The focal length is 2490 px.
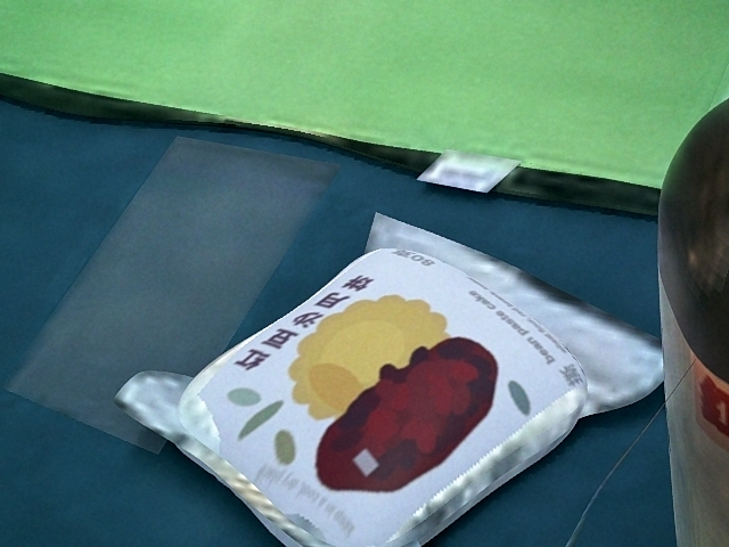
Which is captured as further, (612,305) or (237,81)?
(237,81)

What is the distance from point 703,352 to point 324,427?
0.542 feet

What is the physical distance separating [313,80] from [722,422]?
288 mm

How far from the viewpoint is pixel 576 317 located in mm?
659

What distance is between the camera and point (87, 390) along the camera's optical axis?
2.223 ft

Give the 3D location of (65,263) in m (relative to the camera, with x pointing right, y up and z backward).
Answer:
(-0.086, 0.003, -0.715)

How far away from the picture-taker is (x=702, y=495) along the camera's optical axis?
519 mm

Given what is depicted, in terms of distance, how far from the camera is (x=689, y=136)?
19.34 inches

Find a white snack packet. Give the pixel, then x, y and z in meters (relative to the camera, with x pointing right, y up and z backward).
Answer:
(416,445), at (0.013, -0.043, -0.624)

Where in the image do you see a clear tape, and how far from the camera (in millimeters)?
(146, 300), 700 millimeters

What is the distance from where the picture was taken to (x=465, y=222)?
706 mm

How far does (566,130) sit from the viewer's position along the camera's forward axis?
0.722m

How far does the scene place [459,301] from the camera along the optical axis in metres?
0.656

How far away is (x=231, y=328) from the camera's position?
687mm

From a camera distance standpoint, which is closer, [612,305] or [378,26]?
[612,305]

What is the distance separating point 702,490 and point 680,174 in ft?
0.235

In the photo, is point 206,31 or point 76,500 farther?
point 206,31

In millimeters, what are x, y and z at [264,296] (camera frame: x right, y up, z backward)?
(-28, -7, -695)

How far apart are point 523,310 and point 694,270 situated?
186 millimetres
